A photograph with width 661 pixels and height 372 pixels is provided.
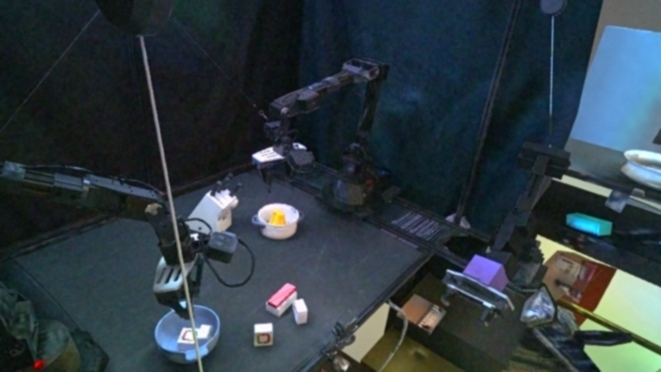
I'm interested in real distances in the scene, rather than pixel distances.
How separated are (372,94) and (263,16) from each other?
0.47 metres

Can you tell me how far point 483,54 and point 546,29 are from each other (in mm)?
158

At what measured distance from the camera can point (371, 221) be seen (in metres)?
1.31

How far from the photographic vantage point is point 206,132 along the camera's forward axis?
135.5 centimetres

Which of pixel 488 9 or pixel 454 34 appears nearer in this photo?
pixel 488 9

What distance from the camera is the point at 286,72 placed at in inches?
61.20

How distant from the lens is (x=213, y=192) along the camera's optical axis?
1095 millimetres

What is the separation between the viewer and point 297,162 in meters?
1.01

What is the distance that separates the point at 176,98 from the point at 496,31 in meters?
0.92

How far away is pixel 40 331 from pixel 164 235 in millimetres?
279

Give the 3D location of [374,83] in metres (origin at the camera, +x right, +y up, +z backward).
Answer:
(0.132, 0.305, -1.222)

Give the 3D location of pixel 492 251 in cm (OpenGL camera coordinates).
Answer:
(30.6, -12.3, -77.7)

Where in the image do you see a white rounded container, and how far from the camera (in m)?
(635, 168), 1.250 m

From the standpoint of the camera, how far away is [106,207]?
624 millimetres

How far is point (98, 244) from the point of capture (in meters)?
1.08

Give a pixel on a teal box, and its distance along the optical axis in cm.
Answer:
(588, 226), 136.5 cm

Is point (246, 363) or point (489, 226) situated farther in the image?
point (489, 226)

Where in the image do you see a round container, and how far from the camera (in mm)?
[291,228], 1171 mm

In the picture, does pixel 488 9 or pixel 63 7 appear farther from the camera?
pixel 488 9

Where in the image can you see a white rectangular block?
(293, 296)

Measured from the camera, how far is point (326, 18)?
1392mm

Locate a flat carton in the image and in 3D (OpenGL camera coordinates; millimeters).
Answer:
(420, 317), at (282, -412, -1293)
